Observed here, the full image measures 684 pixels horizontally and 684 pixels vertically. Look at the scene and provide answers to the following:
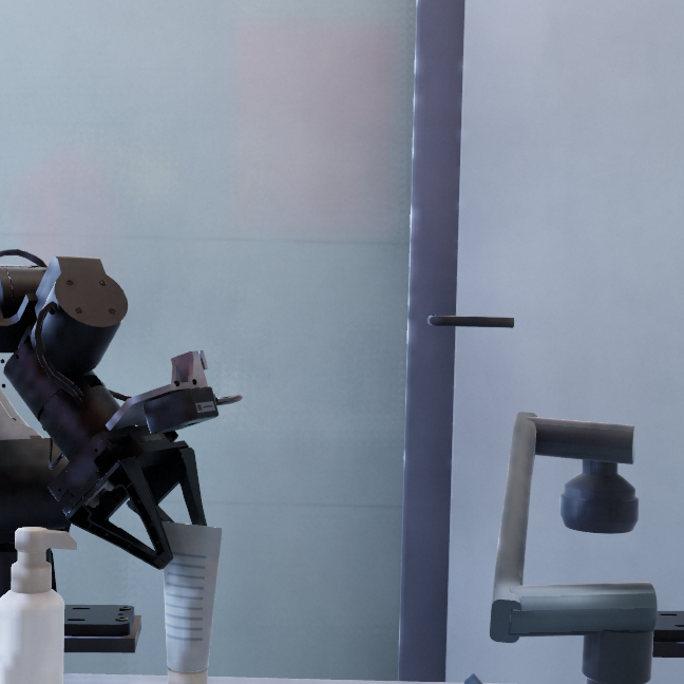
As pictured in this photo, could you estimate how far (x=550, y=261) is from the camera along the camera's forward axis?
2.040 meters

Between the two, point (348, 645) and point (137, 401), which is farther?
point (348, 645)

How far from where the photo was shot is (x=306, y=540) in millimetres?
2074

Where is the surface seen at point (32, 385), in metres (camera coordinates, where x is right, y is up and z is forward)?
(-0.237, -0.033, 1.031)

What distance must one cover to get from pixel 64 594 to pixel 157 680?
1.073 meters

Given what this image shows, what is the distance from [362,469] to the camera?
207.3 centimetres

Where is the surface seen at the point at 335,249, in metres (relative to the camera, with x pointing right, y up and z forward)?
(-0.011, 0.140, 2.061)

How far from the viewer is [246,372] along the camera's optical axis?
2.063 m

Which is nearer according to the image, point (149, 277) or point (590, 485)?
point (590, 485)

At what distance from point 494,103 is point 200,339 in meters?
0.566

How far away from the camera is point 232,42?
2.047m

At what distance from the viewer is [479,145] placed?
2.031 meters

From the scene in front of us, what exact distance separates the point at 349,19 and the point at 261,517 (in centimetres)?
76.7

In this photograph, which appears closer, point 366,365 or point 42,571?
point 42,571

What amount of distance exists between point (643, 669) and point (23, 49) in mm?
1649

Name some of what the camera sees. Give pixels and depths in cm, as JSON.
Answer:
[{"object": "white container", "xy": [179, 588], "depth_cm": 99.4}]

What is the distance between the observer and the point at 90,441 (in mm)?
983

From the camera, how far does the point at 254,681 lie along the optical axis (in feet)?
3.418
